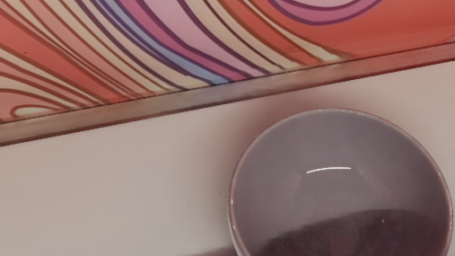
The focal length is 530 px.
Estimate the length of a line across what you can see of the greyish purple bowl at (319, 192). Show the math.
Actual size ≈ 15.6 cm
Edges: (232, 241), (438, 166)
Apparent size = √((438 − 232)² + (241 − 166)²) = 219 px
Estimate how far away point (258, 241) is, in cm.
38.3
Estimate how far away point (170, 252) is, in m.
0.39
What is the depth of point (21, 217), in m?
0.39
